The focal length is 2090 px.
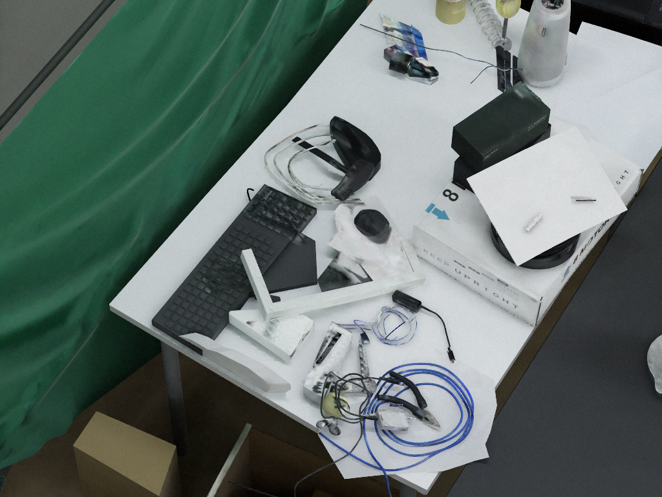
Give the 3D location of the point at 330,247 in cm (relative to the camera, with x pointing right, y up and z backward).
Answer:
(-0.2, 0.2, -464.0)

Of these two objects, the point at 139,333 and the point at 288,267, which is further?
the point at 139,333

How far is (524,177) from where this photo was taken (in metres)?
4.472

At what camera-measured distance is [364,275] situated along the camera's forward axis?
14.957 feet

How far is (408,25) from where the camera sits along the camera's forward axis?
495.6cm

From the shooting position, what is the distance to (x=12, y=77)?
4.820 meters

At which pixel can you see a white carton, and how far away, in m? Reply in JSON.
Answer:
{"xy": [451, 232], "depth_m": 4.529}

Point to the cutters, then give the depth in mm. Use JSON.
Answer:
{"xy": [421, 403], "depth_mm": 4419}

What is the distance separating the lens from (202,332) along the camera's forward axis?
4495 millimetres

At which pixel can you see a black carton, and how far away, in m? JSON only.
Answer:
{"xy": [483, 131], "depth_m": 4.484}

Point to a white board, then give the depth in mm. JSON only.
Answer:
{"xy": [563, 168], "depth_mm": 4506}

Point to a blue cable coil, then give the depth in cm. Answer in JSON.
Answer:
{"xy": [423, 444], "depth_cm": 438.5}

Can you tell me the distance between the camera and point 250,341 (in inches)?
177.74

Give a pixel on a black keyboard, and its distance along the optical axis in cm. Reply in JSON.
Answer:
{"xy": [249, 230], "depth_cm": 463.0}

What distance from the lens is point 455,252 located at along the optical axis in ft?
14.795

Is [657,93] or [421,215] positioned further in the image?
[657,93]

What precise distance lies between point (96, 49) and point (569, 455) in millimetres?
1299

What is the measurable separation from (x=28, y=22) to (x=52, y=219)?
936mm

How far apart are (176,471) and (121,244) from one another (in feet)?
1.988

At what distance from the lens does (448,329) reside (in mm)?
4534

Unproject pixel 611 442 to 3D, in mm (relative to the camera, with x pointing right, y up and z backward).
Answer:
(587, -406, -4365)

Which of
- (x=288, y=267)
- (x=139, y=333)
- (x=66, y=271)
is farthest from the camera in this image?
(x=139, y=333)

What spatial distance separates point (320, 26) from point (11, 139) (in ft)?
4.383
